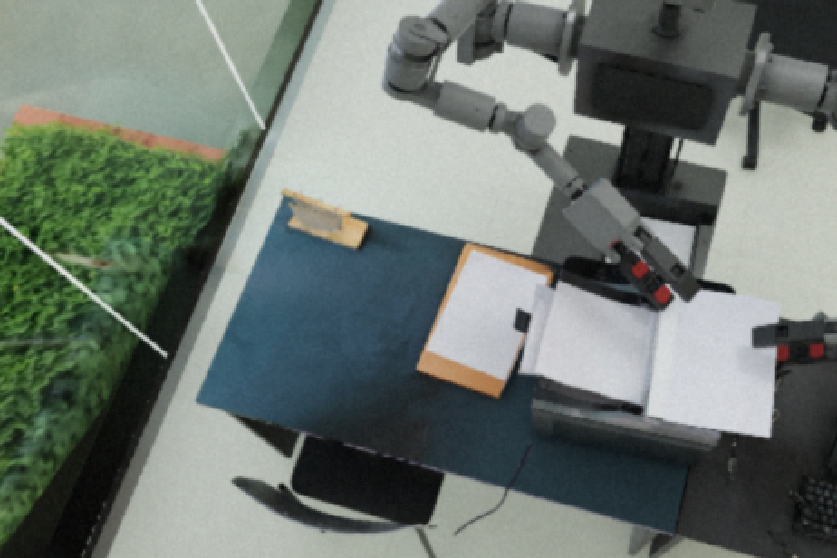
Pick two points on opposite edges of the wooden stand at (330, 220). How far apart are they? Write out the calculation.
Real size ≈ 20.6 cm
Opposite edges: (290, 206), (365, 233)
Size in pixels = √((365 - 290)² + (233 - 206)²) = 80 px
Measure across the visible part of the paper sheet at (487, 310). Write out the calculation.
Real size ≈ 29.5 cm
Opposite edges: (465, 365), (508, 263)
Size in pixels = √((508 - 465)² + (365 - 263)²) = 111 px
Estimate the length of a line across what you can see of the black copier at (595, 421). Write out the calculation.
Real size ≈ 40.9 cm
Opposite edges: (532, 402), (706, 454)
Size in pixels = √((706 - 532)² + (454 - 402)²) = 182 px
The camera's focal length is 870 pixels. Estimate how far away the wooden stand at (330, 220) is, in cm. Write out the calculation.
Depth = focal length × real size / size in pixels = 870 × 20.6 / 80 = 224.0 cm
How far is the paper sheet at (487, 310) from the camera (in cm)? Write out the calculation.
Depth = focal length × real size / size in pixels = 870 × 29.5 / 111 = 231.2 cm
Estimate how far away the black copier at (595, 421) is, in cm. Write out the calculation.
Depth = focal length × real size / size in pixels = 870 × 40.9 / 182 = 195.5 cm
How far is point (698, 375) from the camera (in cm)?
180.0
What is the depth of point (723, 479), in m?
2.03
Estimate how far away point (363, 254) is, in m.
2.28
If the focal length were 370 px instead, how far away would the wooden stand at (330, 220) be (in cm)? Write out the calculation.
Depth = focal length × real size / size in pixels = 370 × 20.6 / 80 = 95.3 cm
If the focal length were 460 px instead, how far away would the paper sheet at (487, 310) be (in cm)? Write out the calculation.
Depth = focal length × real size / size in pixels = 460 × 29.5 / 111 = 122.3 cm
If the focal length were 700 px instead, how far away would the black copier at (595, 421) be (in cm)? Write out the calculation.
Depth = focal length × real size / size in pixels = 700 × 40.9 / 182 = 157.3 cm
